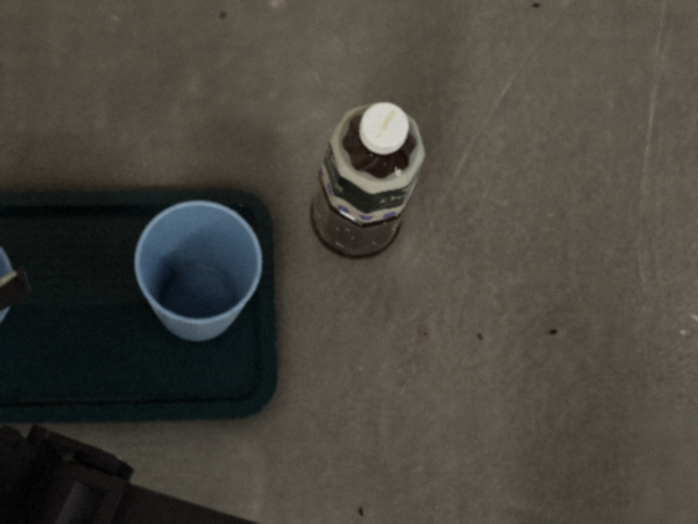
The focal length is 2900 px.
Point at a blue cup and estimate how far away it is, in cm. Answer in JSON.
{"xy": [205, 281], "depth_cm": 198.9}
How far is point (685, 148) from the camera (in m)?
2.063
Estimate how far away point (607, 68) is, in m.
2.076
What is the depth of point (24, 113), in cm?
202.2
